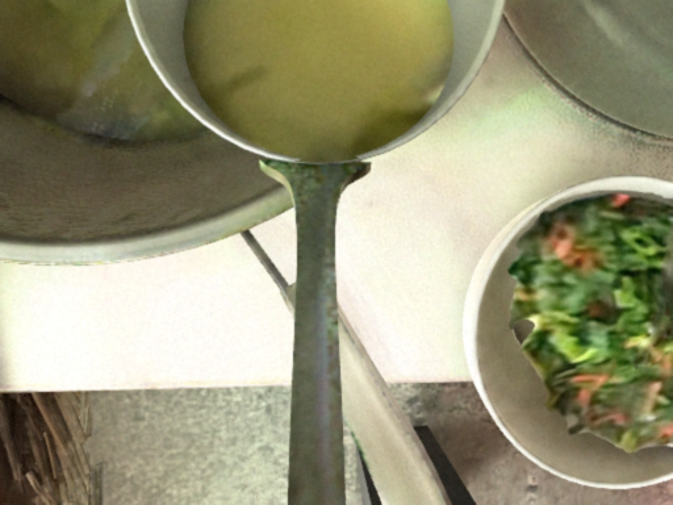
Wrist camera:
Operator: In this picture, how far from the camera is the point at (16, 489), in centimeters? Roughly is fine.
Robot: 90
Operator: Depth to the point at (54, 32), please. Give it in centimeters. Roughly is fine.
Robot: 24
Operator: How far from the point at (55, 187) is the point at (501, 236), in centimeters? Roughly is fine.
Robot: 20
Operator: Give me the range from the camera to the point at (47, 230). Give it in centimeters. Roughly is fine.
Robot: 19
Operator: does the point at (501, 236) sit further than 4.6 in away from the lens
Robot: Yes.
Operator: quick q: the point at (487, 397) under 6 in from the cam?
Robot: No.
